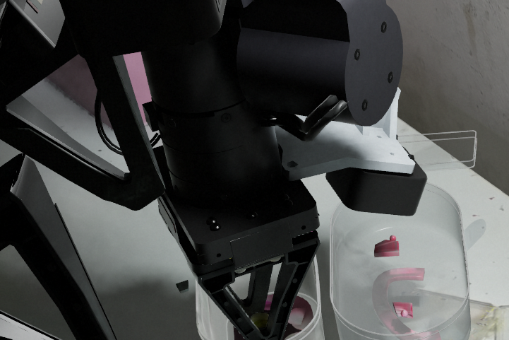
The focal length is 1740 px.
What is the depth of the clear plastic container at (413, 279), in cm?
100.7
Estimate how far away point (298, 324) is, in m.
1.045
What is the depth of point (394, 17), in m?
0.814
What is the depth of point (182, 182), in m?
0.877
